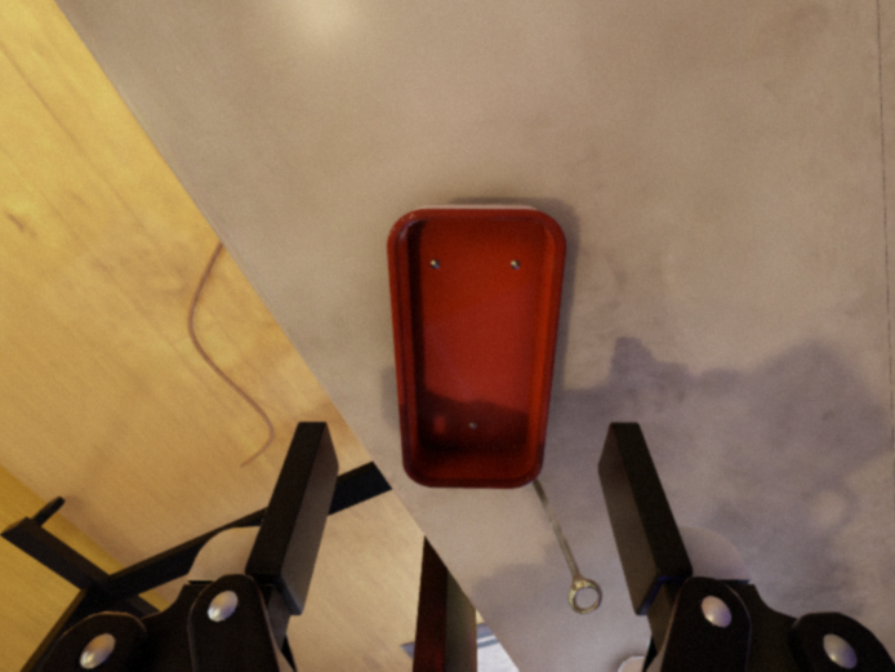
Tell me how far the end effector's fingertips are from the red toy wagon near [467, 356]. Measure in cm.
The gap is 3.0 centimeters.

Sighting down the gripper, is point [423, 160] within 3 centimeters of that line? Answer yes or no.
no

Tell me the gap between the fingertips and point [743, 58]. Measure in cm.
Around 13.7 centimeters, I'd say.

